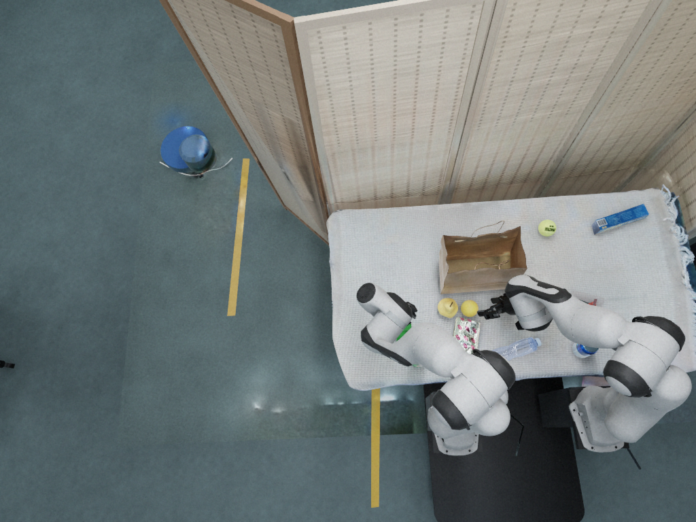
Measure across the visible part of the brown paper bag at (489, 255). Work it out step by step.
Actual size ~ 30.7 cm
Edges: (439, 260), (524, 253)
Size in the image = sqrt((524 - 439)**2 + (260 - 253)**2) = 85 px
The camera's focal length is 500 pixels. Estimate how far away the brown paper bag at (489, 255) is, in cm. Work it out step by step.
Depth = focal length * actual size / size in the image = 500 * 30.7 / 85 = 180.6 cm
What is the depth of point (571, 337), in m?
1.36
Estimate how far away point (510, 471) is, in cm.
229.1
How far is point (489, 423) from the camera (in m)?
1.22
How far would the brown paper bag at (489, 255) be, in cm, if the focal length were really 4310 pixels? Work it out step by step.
Depth = focal length * actual size / size in the image = 4310 * 30.7 / 85 = 1556.7 cm
